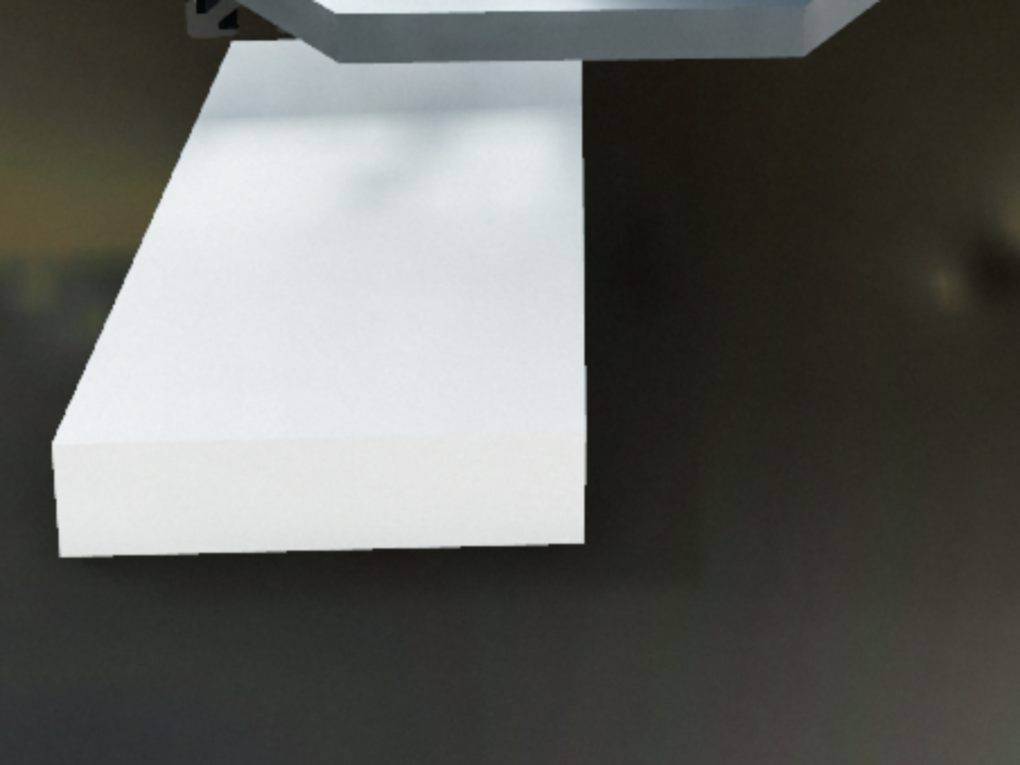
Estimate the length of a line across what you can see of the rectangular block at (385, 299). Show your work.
Actual span ≈ 8.9 cm
Edge pixels: (117, 299), (584, 299)
Span in pixels = 584 − 117 = 467 px
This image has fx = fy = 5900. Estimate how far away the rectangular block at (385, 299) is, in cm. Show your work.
Distance from the camera = focal length × actual span / span in pixels = 5900 × 8.9 / 467 = 112.4 cm
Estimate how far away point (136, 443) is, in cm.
109.8
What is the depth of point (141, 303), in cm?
112.4
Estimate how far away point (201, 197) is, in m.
1.145
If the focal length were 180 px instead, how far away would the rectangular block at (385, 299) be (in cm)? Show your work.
Distance from the camera = focal length × actual span / span in pixels = 180 × 8.9 / 467 = 3.4 cm
